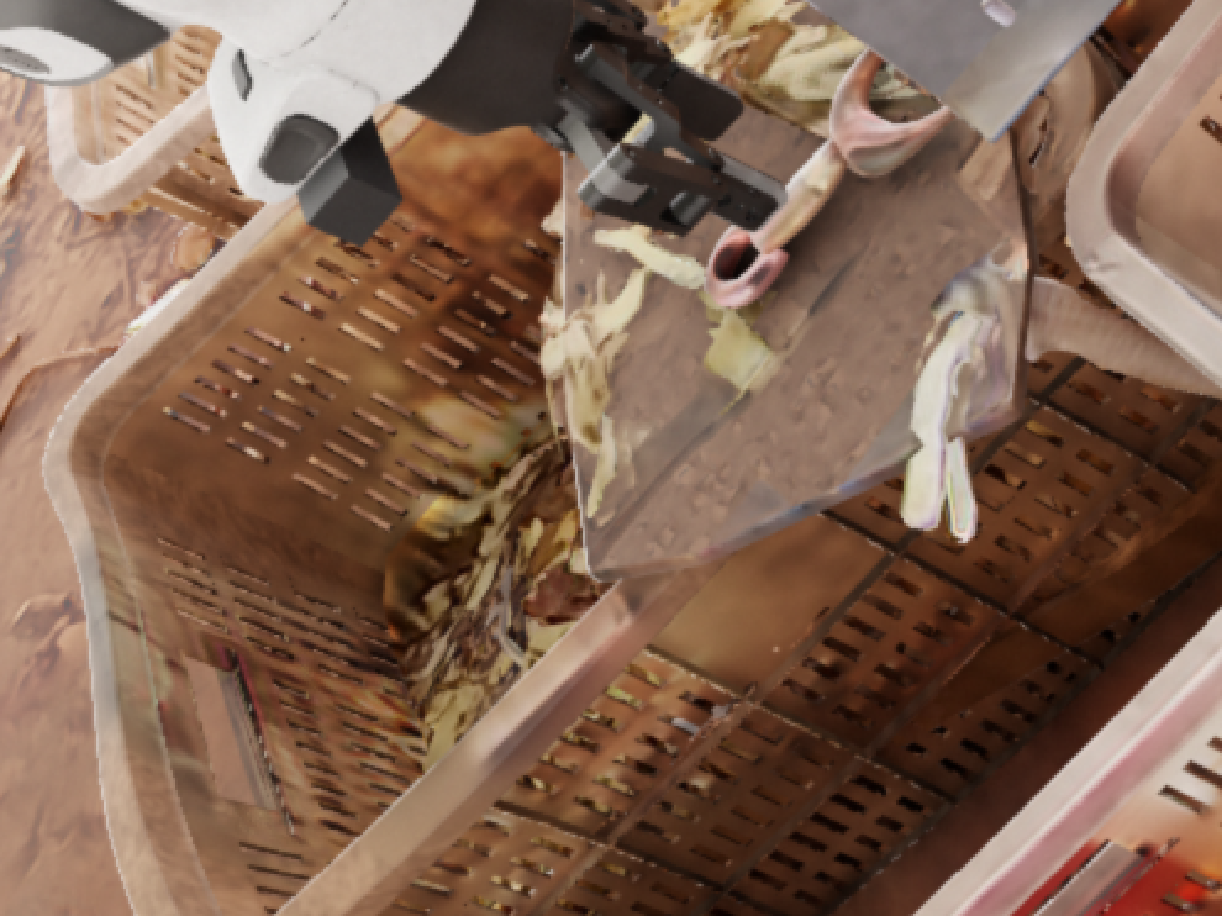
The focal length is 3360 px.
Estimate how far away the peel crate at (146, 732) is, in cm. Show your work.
Physical span ≈ 42.2 cm
Edge pixels: (249, 220), (883, 867)
Span in the image = sqrt((883 - 249)^2 + (867 - 220)^2) = 906 px
Distance from the camera = focal length * physical span / span in the image = 3360 * 42.2 / 906 = 156.5 cm
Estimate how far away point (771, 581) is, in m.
1.363
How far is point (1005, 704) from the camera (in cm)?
151.3
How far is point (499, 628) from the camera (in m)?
1.585
